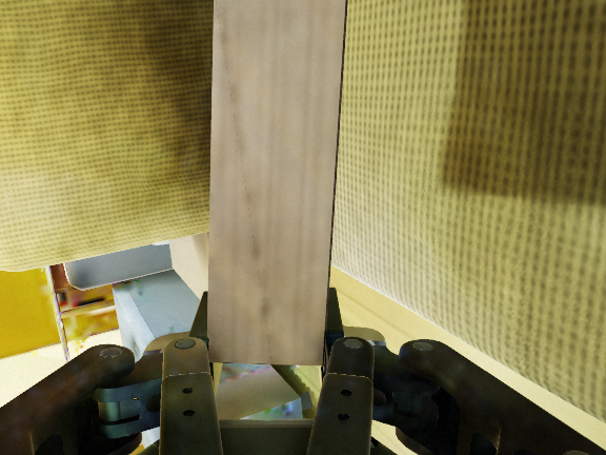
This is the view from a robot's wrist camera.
Looking through the camera, point (x=215, y=156) is about 15.3 cm away.
Looking through the camera, point (x=170, y=140) is about 68.0 cm away.
Looking through the camera, point (x=503, y=133) is about 29.4 cm away.
Looking through the camera, point (x=504, y=256) is about 29.9 cm away.
Looking through the camera, point (x=16, y=120) is about 60.7 cm away.
Looking through the camera, point (x=246, y=272) is about 16.1 cm away.
